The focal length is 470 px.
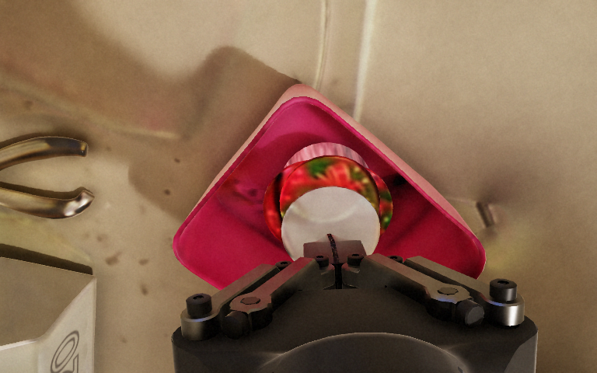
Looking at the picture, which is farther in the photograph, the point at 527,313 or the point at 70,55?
the point at 527,313

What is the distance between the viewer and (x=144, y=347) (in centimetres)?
32.0

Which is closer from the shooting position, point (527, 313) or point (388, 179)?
point (388, 179)

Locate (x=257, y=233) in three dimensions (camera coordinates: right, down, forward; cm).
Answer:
(-2.5, 2.9, 28.3)

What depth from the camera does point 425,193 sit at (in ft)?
0.680

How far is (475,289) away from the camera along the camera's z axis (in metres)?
0.123

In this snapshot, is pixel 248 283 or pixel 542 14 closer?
pixel 248 283

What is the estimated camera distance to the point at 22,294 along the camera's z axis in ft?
0.831

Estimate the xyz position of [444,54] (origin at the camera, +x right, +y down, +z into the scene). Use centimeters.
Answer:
(7.7, -7.0, 24.7)

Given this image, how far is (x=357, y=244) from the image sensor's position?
191 millimetres

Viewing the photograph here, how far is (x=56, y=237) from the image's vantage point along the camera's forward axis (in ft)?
0.941

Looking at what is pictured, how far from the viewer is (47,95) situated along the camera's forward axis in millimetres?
254

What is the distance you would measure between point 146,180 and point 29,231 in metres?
0.082

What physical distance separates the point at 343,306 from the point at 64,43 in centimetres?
20.6

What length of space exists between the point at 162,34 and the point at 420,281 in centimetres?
18.6

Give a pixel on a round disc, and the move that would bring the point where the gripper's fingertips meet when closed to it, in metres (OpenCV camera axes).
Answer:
(276, 224), offset (-0.027, -0.006, 0.019)

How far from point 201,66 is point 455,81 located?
137mm

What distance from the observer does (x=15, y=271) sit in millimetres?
268
